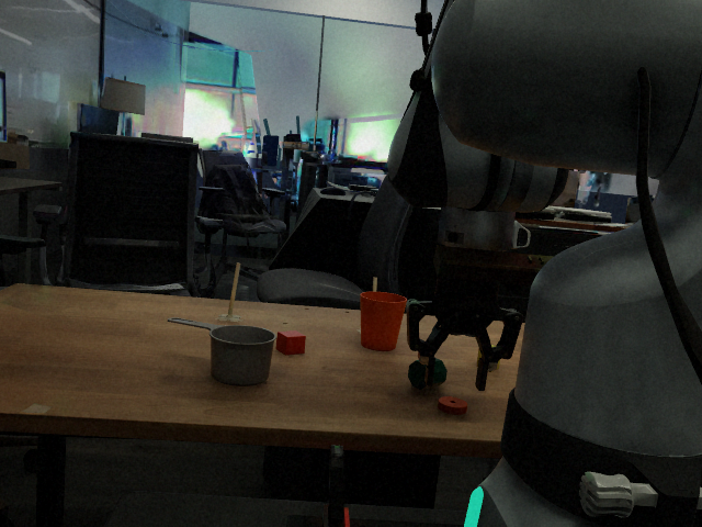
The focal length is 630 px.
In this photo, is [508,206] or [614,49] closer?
[614,49]

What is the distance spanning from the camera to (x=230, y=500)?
1.877ft

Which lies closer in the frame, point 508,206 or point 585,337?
point 585,337

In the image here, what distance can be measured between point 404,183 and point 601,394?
34.4 centimetres

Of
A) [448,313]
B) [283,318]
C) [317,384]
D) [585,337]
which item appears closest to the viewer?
[585,337]

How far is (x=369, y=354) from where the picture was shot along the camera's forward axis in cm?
99.5

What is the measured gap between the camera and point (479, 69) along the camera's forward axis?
32.0 centimetres

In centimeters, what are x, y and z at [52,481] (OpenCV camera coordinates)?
(-58.7, 42.7, 122.8)

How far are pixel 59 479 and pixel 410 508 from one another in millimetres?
927

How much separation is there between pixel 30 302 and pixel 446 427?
0.768 metres

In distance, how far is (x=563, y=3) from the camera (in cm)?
30.4

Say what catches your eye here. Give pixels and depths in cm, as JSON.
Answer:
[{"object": "orange cup", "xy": [376, 307], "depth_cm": 99.4}, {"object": "grey pot", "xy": [237, 357], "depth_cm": 78.3}, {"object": "red cube", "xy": [289, 342], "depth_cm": 94.0}]

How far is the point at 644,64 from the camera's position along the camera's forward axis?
11.67 inches

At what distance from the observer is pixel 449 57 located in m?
0.332

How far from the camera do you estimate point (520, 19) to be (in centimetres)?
31.0

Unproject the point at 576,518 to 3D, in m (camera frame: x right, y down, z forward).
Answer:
(0.115, 0.130, 0.324)

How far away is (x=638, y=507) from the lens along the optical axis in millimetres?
312

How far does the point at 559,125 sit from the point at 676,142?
0.056 meters
